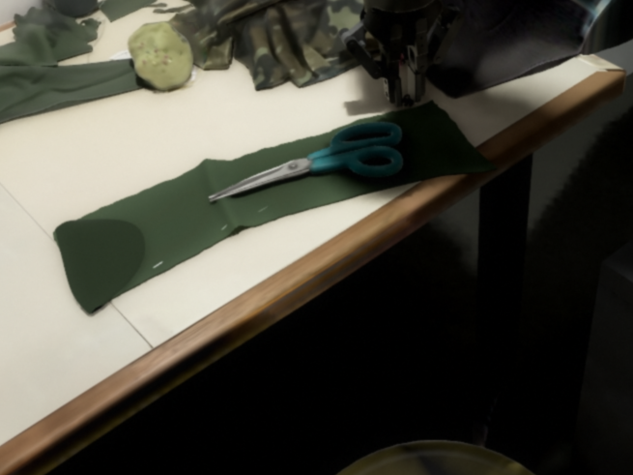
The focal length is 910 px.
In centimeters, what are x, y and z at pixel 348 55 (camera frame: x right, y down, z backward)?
(3.7, -20.8, -104.5)

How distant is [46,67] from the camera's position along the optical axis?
1088 mm

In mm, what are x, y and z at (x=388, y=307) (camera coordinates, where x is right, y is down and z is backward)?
(139, 136, -1777)

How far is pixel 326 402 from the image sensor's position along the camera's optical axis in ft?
5.339

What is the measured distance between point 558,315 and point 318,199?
973 mm

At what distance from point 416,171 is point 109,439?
3.133ft

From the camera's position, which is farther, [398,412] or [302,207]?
[398,412]

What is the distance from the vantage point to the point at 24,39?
113.2 centimetres

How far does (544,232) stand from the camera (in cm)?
188.2

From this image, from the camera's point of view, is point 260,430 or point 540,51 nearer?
point 540,51

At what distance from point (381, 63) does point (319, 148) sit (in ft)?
0.364

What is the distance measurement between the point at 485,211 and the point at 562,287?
27.15 inches

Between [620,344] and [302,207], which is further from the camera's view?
[302,207]

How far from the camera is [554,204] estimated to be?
1941mm

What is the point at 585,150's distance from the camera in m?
2.063

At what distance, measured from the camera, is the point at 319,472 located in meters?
1.526

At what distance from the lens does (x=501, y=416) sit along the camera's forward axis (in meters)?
1.418
